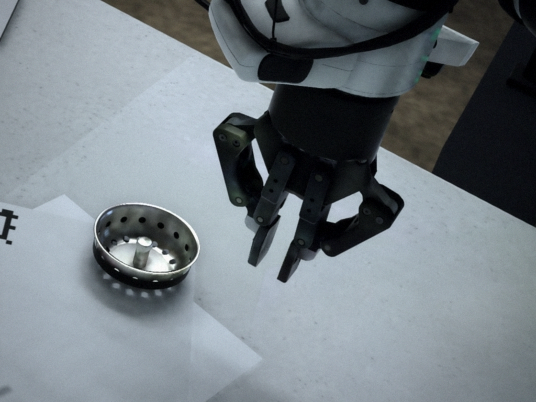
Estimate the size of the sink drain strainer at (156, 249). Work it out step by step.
True size ≈ 7.8 cm
Opposite edges: (93, 231), (195, 260)
Size in pixels = sqrt((195 - 93)^2 + (260 - 231)^2) = 106 px
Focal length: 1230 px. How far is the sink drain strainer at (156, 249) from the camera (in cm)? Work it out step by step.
Depth = focal length * true size / size in pixels = 1230 * 7.8 / 106 = 90.5 cm
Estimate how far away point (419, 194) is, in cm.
113.5
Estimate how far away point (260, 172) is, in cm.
109.0
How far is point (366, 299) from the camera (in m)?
0.996
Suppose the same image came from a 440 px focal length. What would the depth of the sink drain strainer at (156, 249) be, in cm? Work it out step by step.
Depth = focal length * true size / size in pixels = 440 * 7.8 / 106 = 32.4 cm
